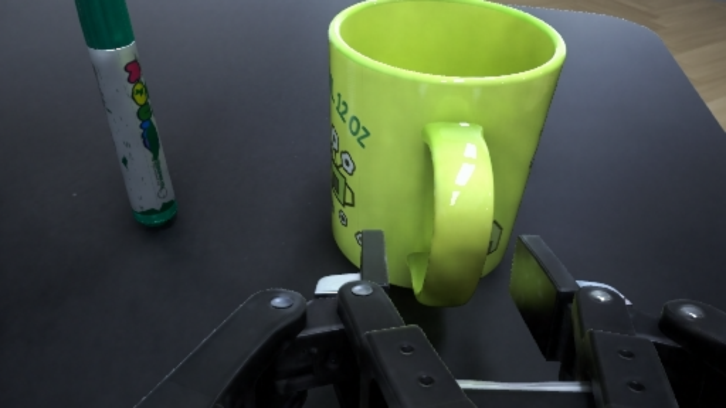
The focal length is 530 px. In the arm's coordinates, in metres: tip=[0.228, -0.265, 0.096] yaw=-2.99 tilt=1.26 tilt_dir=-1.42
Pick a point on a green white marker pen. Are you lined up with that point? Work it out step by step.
Green white marker pen: pixel (149, 159)
Where the gripper would land if it went straight down: (440, 285)
Gap right in the image: about -0.117 m
Gap up in the image: about 0.062 m
Image right, in the arm's axes = (cos(yaw), sin(yaw)) = (cos(-2.99), sin(-2.99)) = (-0.989, -0.151)
Image up, in the arm's axes = (-sin(yaw), cos(yaw)) = (0.151, -0.989)
Move = gap right * image right + gap up * image up = -0.117 * (-0.989, -0.151) + 0.062 * (0.151, -0.989) = (0.125, -0.044) m
New position = tip + move = (0.228, -0.265) + (0.125, -0.044) = (0.353, -0.309) m
Length of the move = sqrt(0.125^2 + (-0.044)^2) = 0.133 m
Lined up (within 0.02 m)? 0.133 >= 0.02, so no
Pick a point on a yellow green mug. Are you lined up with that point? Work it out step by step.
Yellow green mug: pixel (404, 170)
Where the gripper would land if it went straight down: (440, 285)
Gap right in the image: about -0.013 m
Gap up in the image: about 0.027 m
Image right, in the arm's axes = (cos(yaw), sin(yaw)) = (cos(-2.99), sin(-2.99)) = (-0.989, -0.151)
Image up, in the arm's axes = (-sin(yaw), cos(yaw)) = (0.151, -0.989)
Move = gap right * image right + gap up * image up = -0.013 * (-0.989, -0.151) + 0.027 * (0.151, -0.989) = (0.017, -0.025) m
New position = tip + move = (0.228, -0.265) + (0.017, -0.025) = (0.245, -0.290) m
Length of the move = sqrt(0.017^2 + (-0.025)^2) = 0.030 m
Lined up (within 0.02 m)? 0.030 >= 0.02, so no
